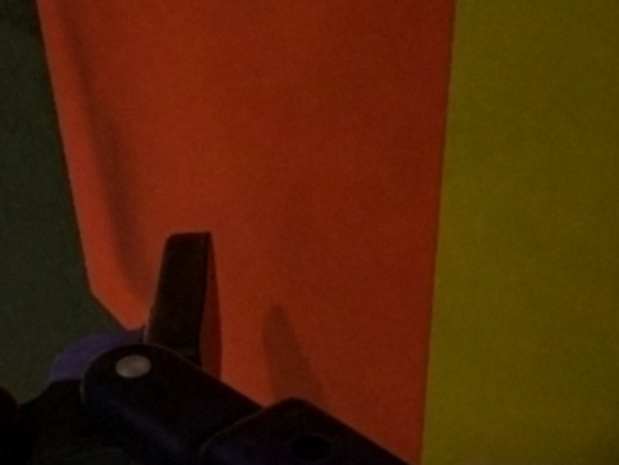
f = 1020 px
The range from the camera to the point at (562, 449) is 12.7 centimetres.
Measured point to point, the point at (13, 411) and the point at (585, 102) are 6.8 centimetres apart.
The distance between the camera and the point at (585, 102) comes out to 10.3 centimetres.
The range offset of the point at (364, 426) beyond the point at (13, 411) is 5.8 centimetres.
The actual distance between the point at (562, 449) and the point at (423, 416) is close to 2.8 centimetres.
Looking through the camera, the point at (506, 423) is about 13.4 centimetres away.
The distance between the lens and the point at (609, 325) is 11.2 centimetres.
